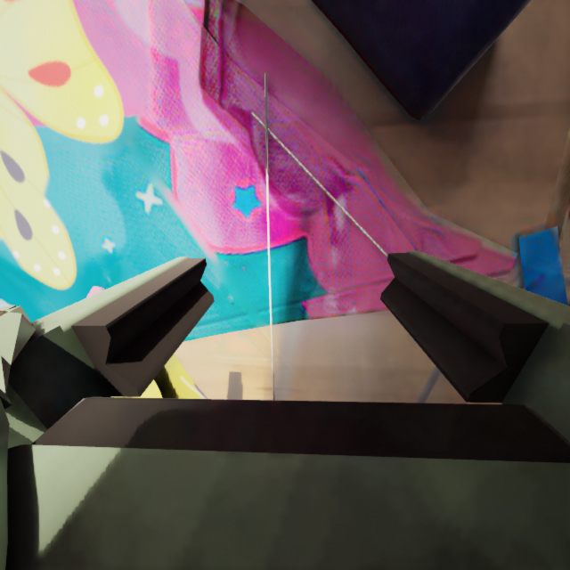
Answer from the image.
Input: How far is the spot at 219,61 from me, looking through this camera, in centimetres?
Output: 14.4
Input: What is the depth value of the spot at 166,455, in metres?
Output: 0.018
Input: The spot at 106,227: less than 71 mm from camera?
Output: No
